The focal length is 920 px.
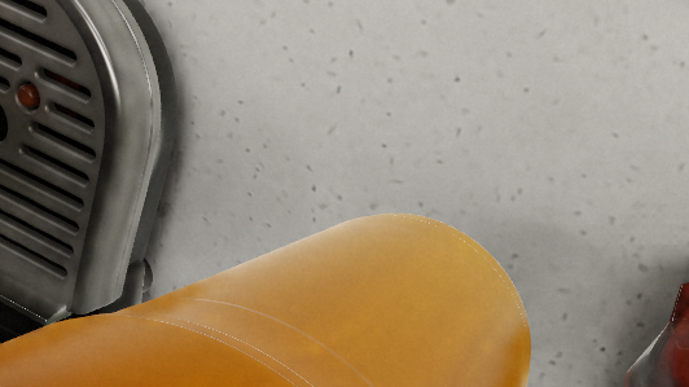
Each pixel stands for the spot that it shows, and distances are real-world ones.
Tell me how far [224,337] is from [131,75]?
253mm

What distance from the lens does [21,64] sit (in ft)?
1.278

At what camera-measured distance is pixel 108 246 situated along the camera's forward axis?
15.05 inches

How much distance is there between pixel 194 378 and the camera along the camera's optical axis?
10.7 centimetres

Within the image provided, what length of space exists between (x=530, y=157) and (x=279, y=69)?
106 millimetres

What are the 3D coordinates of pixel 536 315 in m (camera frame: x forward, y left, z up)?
(0.337, -0.072, -0.045)

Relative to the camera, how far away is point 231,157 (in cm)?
39.0

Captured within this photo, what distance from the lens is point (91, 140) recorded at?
363mm

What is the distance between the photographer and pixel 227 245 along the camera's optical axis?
403 mm

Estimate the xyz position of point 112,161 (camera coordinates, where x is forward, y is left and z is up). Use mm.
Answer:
(361, 85, 11)

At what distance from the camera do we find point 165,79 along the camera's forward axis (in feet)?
1.260

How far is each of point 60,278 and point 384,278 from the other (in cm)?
26.5

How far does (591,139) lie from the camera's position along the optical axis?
311 millimetres
